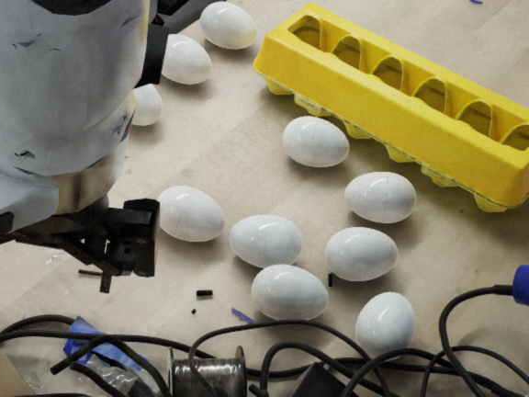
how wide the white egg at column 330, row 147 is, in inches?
2.3
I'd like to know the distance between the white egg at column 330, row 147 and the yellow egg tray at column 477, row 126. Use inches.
6.2
